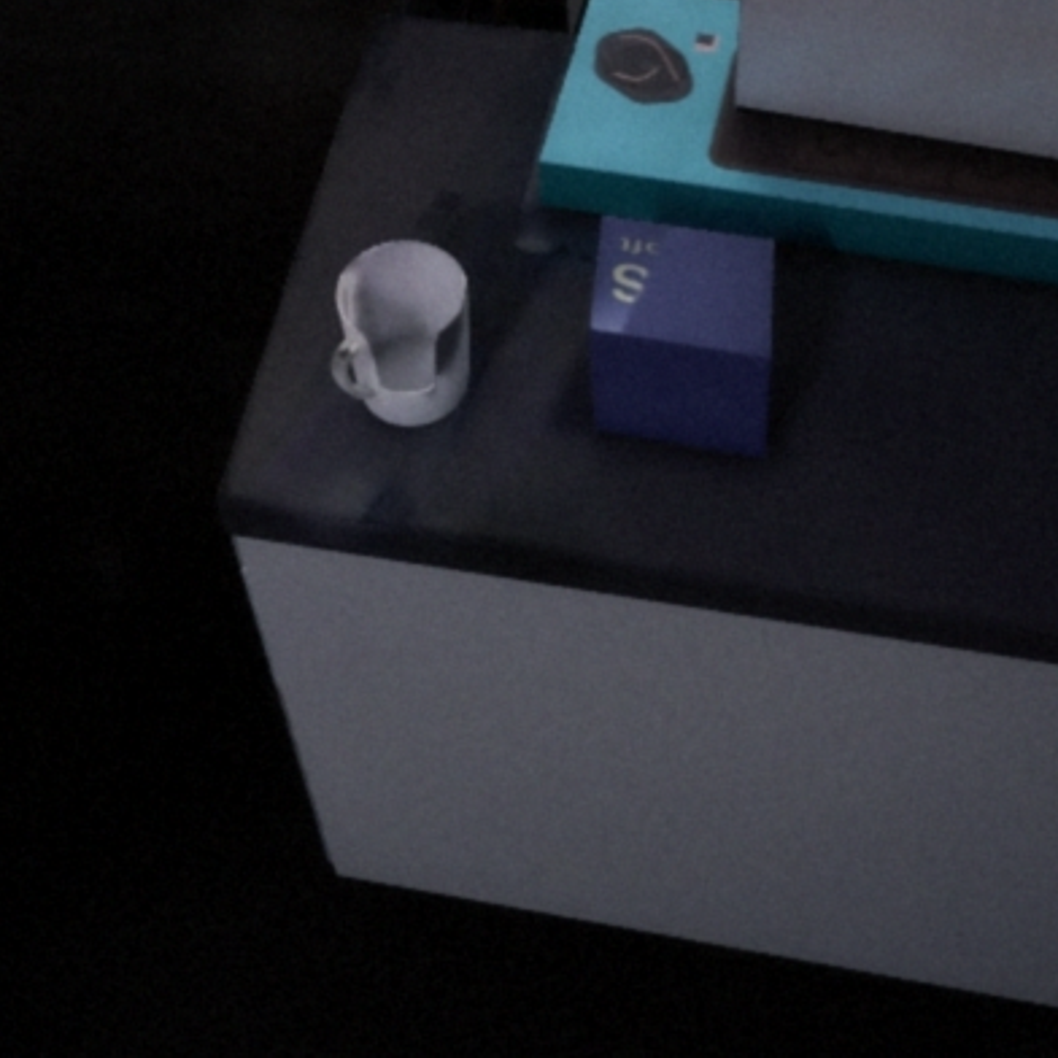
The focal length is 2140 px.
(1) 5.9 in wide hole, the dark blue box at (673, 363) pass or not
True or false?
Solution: True.
